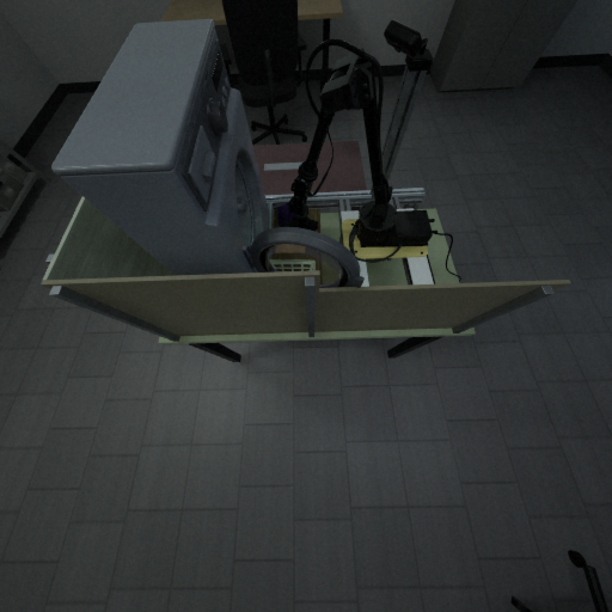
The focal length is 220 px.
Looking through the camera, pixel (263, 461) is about 1267 mm away.
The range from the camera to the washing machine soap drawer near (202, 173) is 309 mm.
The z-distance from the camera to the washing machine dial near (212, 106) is 343 mm.
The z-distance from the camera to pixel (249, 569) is 1101 mm.
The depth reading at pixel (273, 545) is 1131 mm.
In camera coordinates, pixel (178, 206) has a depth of 300 mm.
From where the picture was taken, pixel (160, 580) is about 1096 mm away.
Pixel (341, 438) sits 1299 mm from the camera.
